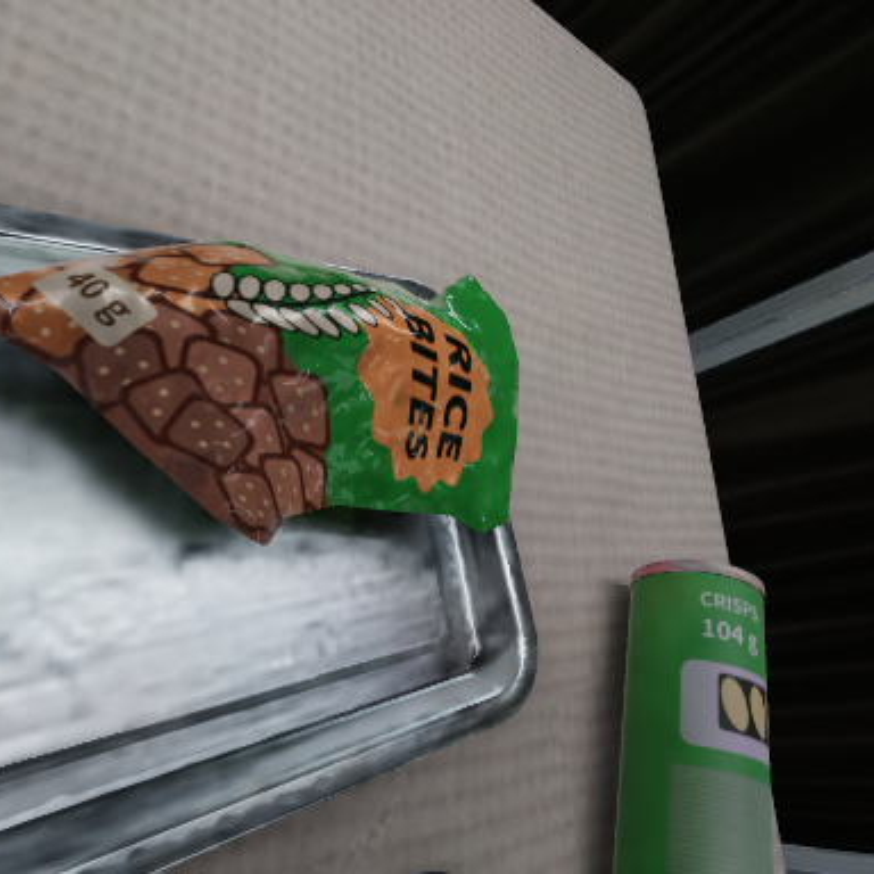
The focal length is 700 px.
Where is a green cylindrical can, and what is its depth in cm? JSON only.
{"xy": [720, 804], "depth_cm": 28.3}
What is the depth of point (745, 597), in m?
0.33
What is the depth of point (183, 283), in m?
0.18
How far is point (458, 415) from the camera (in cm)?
24.2
